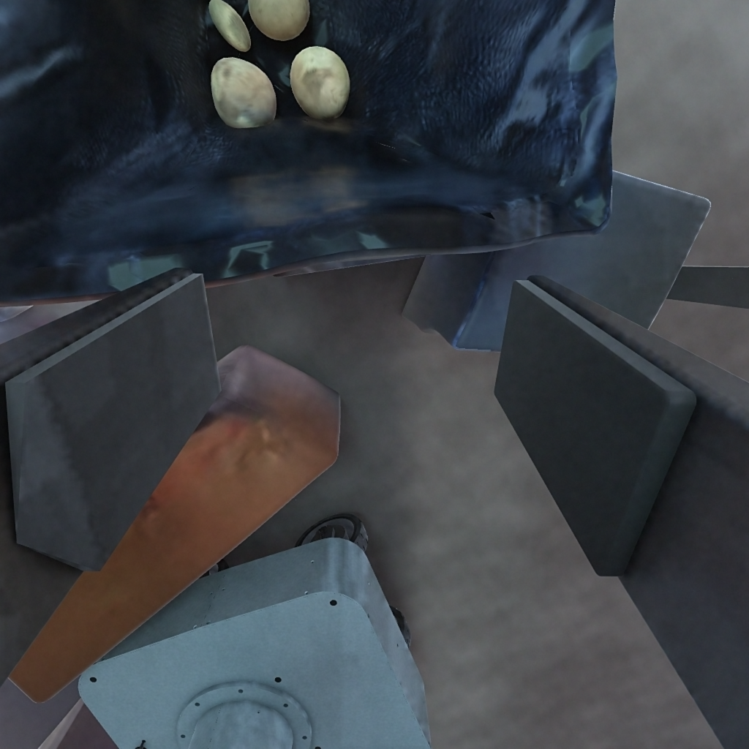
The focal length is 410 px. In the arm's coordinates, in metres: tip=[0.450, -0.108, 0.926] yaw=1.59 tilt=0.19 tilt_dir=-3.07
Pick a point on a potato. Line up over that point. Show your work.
Potato: at (325, 77)
Going straight down, the gripper lands at: (369, 270)
Error right in the picture ≈ -0.031 m
Error up in the picture ≈ 0.139 m
Picture right, in the arm's axes = (cos(yaw), sin(yaw)) = (cos(1.59), sin(1.59)) = (-0.019, 1.000)
Picture up, in the arm's axes = (-sin(yaw), cos(yaw)) = (-1.000, -0.019)
Move = error right · picture right + error up · picture up = -0.031 · (-0.019, 1.000) + 0.139 · (-1.000, -0.019) = (-0.138, -0.034) m
Target = tip + move = (0.450, -0.108) + (-0.138, -0.034) = (0.312, -0.142) m
Distance to move = √((-0.138)² + (-0.034)²) = 0.142 m
Already lined up (within 0.02 m)? 0.142 ≥ 0.02, so no
